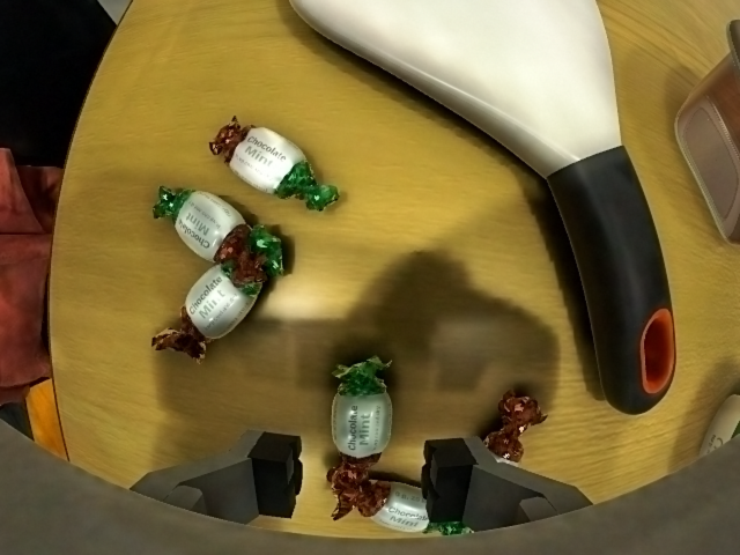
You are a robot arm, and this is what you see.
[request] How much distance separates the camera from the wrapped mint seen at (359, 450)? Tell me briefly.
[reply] 9.2 cm.
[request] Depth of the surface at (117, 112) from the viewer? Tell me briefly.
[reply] That's 10.7 cm.
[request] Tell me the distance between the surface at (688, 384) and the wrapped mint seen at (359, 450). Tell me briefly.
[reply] Straight line: 17.8 cm.
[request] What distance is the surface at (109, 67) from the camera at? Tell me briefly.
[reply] 10.7 cm from the camera.
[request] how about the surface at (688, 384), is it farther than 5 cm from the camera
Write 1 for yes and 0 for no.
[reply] 1
